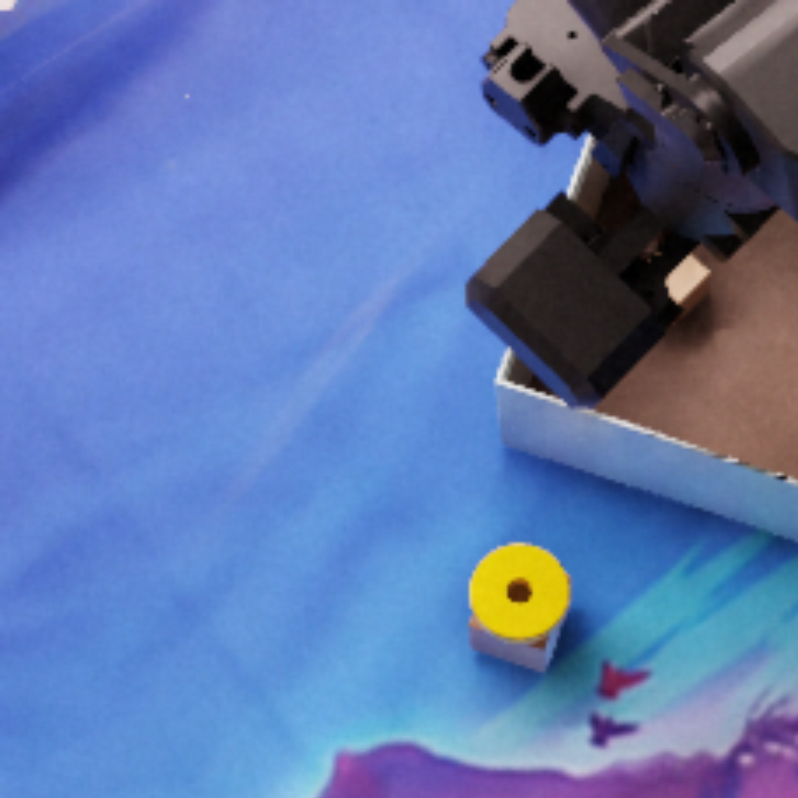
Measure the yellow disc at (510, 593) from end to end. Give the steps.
Real span ≈ 3.7 cm
Endpoints: (469, 593), (570, 593)
Span in the image = 570 - 469 = 101 px
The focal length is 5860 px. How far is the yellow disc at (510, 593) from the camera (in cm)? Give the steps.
Distance from the camera = focal length * real span / span in the image = 5860 * 3.7 / 101 = 214.7 cm
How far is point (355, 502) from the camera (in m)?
2.17
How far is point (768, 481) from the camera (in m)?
2.12
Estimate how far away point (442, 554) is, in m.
2.17
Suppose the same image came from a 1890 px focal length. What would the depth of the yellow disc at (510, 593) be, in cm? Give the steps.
Distance from the camera = focal length * real span / span in the image = 1890 * 3.7 / 101 = 69.2 cm
